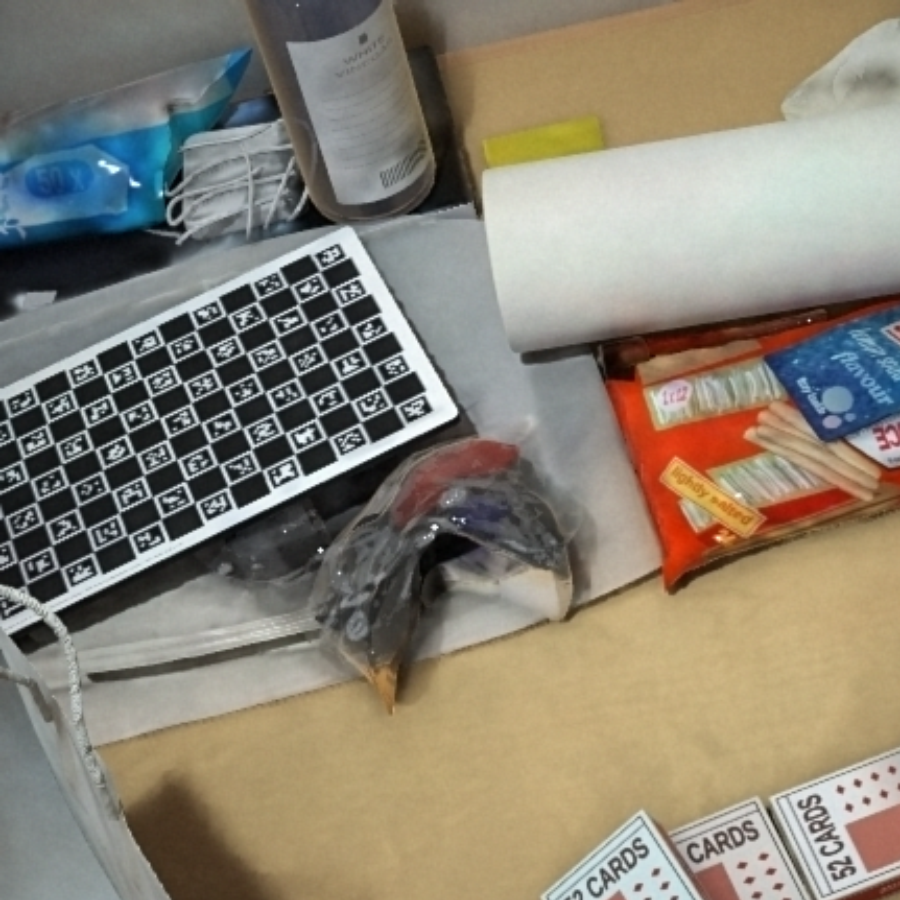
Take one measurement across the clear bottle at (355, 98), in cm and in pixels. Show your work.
Real size ≈ 8.0 cm
Edges: (284, 122), (413, 79)
Size in the image = √((413 - 284)² + (122 - 79)²) = 136 px
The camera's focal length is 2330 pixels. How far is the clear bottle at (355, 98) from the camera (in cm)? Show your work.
Depth = focal length × real size / size in the image = 2330 × 8.0 / 136 = 137.1 cm
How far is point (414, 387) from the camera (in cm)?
129.6
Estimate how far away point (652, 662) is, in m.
1.206
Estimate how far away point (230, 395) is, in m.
1.329
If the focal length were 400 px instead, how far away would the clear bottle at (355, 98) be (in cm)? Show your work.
Depth = focal length × real size / size in the image = 400 × 8.0 / 136 = 23.5 cm
